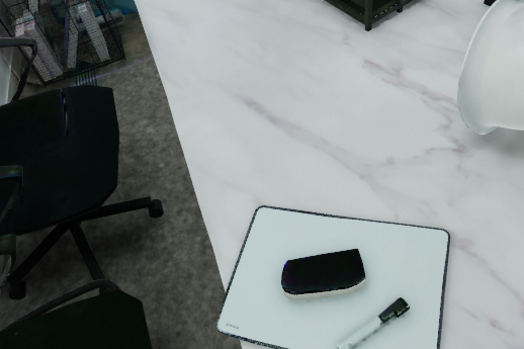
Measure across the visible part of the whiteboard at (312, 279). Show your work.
Physical size ≈ 29.6 cm
Endpoints: (235, 262), (443, 309)
Size in pixels = √((443 − 235)² + (309 − 262)²) = 213 px
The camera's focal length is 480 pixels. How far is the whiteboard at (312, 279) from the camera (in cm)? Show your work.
Distance = focal length × physical size / size in pixels = 480 × 29.6 / 213 = 66.7 cm
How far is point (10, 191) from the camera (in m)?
1.32
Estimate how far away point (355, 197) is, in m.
0.78
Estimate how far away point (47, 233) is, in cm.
179.6
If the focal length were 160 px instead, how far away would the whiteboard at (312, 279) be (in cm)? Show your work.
Distance = focal length × physical size / size in pixels = 160 × 29.6 / 213 = 22.2 cm
